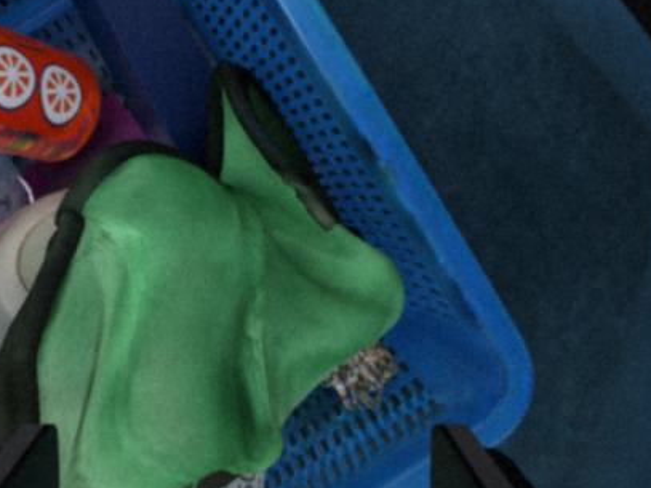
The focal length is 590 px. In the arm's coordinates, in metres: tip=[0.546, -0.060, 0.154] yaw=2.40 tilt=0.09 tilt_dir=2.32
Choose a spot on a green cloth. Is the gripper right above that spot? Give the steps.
Green cloth: at (250, 309)
Spot straight below the gripper: (228, 324)
Gap right in the picture ~ 0.010 m
Gap up in the picture ~ 0.004 m
Picture right, in the arm's axes = (cos(yaw), sin(yaw)) = (cos(2.40), sin(2.40)) = (-0.737, 0.675)
Picture up, in the arm's axes = (-sin(yaw), cos(yaw)) = (-0.675, -0.737)
Move = gap right * picture right + gap up * picture up = 0.010 * (-0.737, 0.675) + 0.004 * (-0.675, -0.737) = (-0.010, 0.004) m
Target = tip + move = (0.546, -0.060) + (-0.010, 0.004) = (0.536, -0.056) m
Length of the move = sqrt((-0.010)**2 + 0.004**2) = 0.011 m
Lined up (within 0.02 m)? 0.011 < 0.02, so yes
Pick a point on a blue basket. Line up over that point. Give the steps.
Blue basket: at (483, 392)
Spot straight below the gripper: (228, 324)
Gap right in the picture ~ 0.127 m
Gap up in the picture ~ -0.052 m
Picture right, in the arm's axes = (cos(yaw), sin(yaw)) = (cos(2.40), sin(2.40)) = (-0.737, 0.675)
Picture up, in the arm's axes = (-sin(yaw), cos(yaw)) = (-0.675, -0.737)
Move = gap right * picture right + gap up * picture up = 0.127 * (-0.737, 0.675) + (-0.052) * (-0.675, -0.737) = (-0.058, 0.124) m
Target = tip + move = (0.546, -0.060) + (-0.058, 0.124) = (0.488, 0.064) m
Length of the move = sqrt((-0.058)**2 + 0.124**2) = 0.137 m
Lined up before the move (within 0.02 m)? 0.137 >= 0.02, so no
